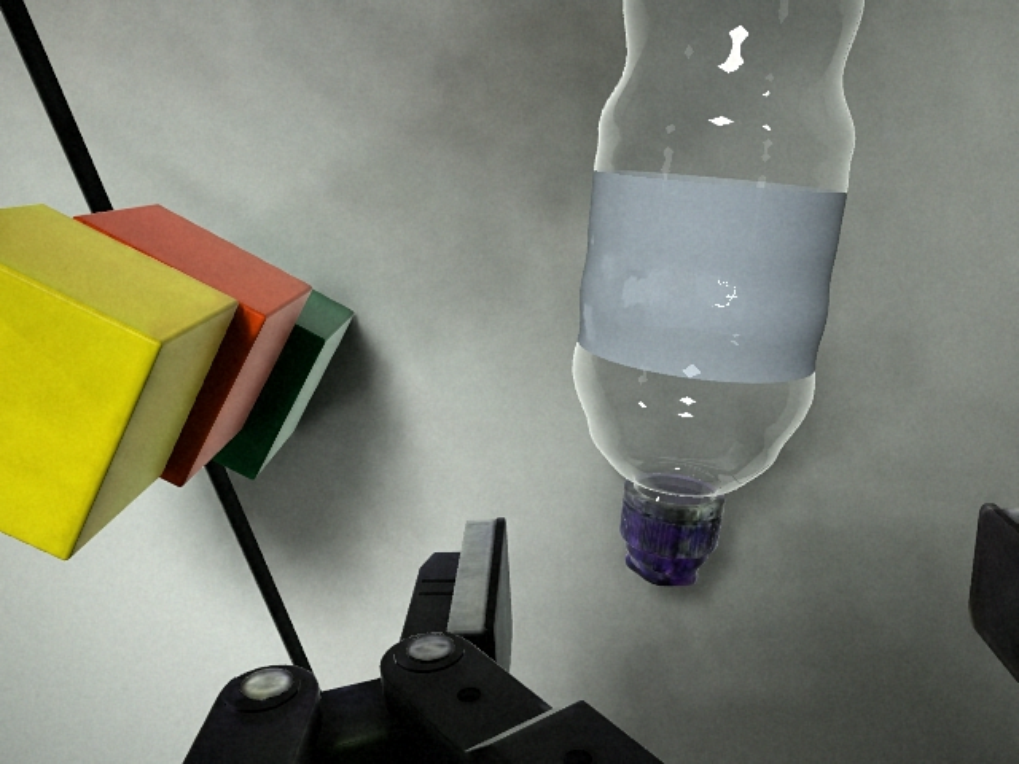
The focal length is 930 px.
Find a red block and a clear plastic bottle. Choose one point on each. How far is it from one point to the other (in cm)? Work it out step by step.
Red block: pixel (279, 301), depth ~ 23.4 cm
Clear plastic bottle: pixel (679, 123), depth ~ 23.7 cm
Gap in the image plane ~ 11.1 cm
Depth gap = 23.7 - 23.4 = 0.3 cm
Total distance = sqrt(gap in the image plane**2 + depth gap**2) = sqrt(11.1**2 + 0.3**2) = 11.1 cm
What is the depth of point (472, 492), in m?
0.335
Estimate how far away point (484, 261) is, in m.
0.314
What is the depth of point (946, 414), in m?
0.325
